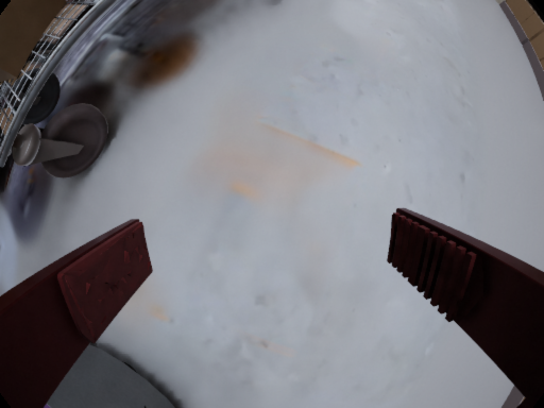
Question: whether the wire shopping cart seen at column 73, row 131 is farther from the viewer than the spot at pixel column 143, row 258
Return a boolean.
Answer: true

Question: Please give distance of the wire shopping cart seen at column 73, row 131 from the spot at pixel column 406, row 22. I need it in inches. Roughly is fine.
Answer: 48

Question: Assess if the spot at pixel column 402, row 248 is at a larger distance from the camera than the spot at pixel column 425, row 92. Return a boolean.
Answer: false

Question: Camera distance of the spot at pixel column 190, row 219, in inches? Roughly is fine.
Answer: 19

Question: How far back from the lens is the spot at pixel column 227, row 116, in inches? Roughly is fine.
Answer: 21

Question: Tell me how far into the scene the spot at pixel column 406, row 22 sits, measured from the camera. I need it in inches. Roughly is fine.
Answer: 25

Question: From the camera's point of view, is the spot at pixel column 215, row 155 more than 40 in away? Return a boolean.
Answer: false

